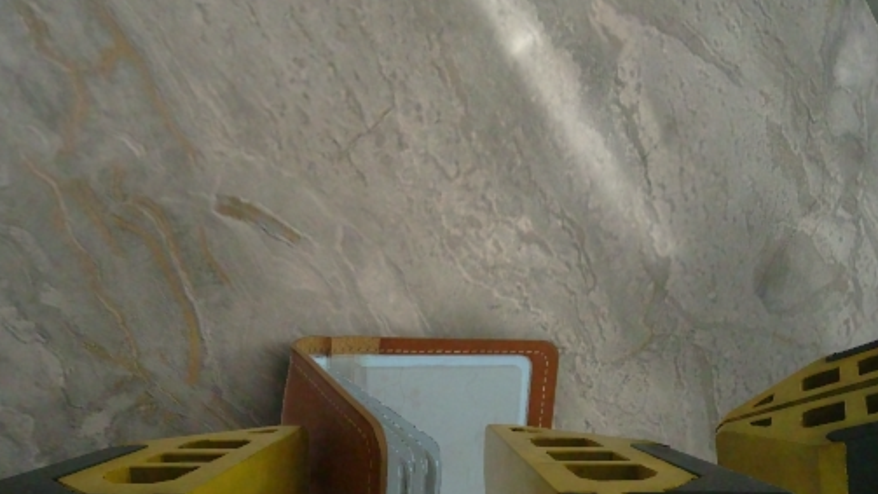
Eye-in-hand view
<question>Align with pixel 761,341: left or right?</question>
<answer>Right.</answer>
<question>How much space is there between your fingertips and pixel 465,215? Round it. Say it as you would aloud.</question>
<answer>Eight centimetres.</answer>
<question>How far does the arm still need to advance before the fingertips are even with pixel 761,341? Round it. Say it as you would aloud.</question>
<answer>Eight centimetres.</answer>
